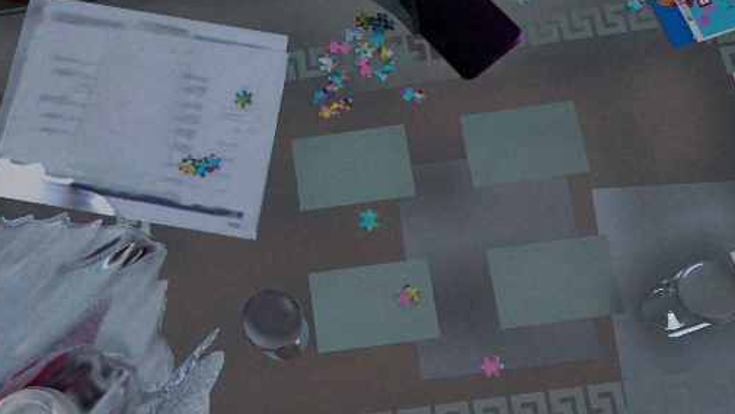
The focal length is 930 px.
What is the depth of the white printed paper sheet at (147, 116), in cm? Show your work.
Actual span ≈ 31.3 cm
Edge pixels: (4, 92), (273, 138)
Span in pixels = √((273 − 4)² + (138 − 92)²) = 273 px
Depth = focal length × actual span / span in pixels = 930 × 31.3 / 273 = 106.6 cm
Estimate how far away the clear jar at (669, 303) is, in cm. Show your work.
Actual span ≈ 5.0 cm
Edge pixels: (659, 283), (684, 333)
Span in pixels = √((684 − 659)² + (333 − 283)²) = 56 px
Depth = focal length × actual span / span in pixels = 930 × 5.0 / 56 = 83.0 cm
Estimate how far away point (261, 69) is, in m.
1.04
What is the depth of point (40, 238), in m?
0.95
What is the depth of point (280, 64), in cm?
104.0
